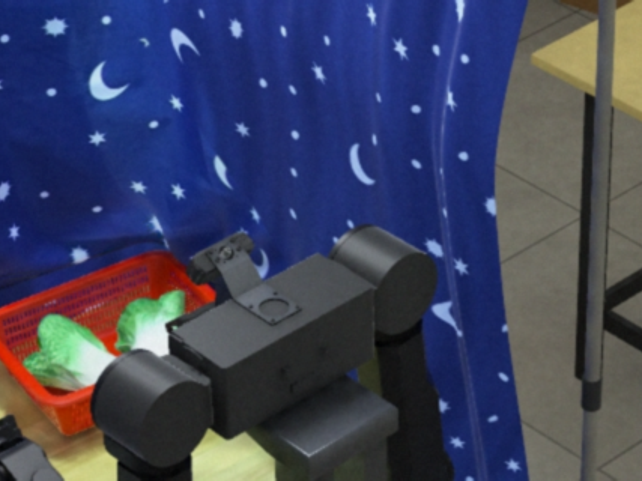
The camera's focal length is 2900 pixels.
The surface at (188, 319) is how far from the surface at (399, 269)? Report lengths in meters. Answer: Approximately 0.53 meters
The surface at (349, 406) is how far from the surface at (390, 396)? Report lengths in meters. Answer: Approximately 0.20 meters
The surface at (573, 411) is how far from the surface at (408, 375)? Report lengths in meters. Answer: Approximately 1.72 meters
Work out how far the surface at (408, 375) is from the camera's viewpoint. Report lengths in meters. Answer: Approximately 3.94 meters
